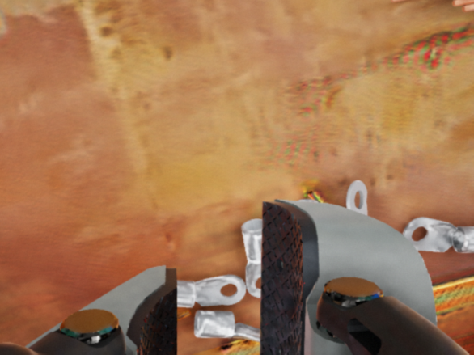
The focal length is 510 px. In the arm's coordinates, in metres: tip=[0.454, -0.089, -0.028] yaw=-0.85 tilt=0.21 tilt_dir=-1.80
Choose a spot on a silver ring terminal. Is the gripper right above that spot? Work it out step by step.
Silver ring terminal: at (185, 297)
Where the gripper would land: (196, 191)
Error right in the picture ≈ -0.005 m
Error up in the picture ≈ -0.036 m
Picture right, in the arm's axes = (cos(yaw), sin(yaw)) = (cos(-0.85), sin(-0.85)) = (0.660, -0.751)
Picture up, in the arm's axes = (-sin(yaw), cos(yaw)) = (0.751, 0.660)
Move = error right * picture right + error up * picture up = -0.005 * (0.660, -0.751) + (-0.036) * (0.751, 0.660) = (-0.030, -0.020) m
Target = tip + move = (0.454, -0.089) + (-0.030, -0.020) = (0.424, -0.109) m
Distance to move = sqrt((-0.030)^2 + (-0.020)^2) = 0.036 m
Lined up (within 0.02 m)? 0.036 >= 0.02, so no
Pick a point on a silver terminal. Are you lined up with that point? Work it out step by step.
Silver terminal: at (442, 231)
Where the gripper would land: (196, 191)
Error right in the picture ≈ 0.096 m
Error up in the picture ≈ -0.021 m
Picture right, in the arm's axes = (cos(yaw), sin(yaw)) = (cos(-0.85), sin(-0.85)) = (0.660, -0.751)
Picture up, in the arm's axes = (-sin(yaw), cos(yaw)) = (0.751, 0.660)
Move = error right * picture right + error up * picture up = 0.096 * (0.660, -0.751) + (-0.021) * (0.751, 0.660) = (0.048, -0.086) m
Target = tip + move = (0.454, -0.089) + (0.048, -0.086) = (0.502, -0.175) m
Distance to move = sqrt(0.048^2 + (-0.086)^2) = 0.098 m
Lined up (within 0.02 m)? 0.098 >= 0.02, so no
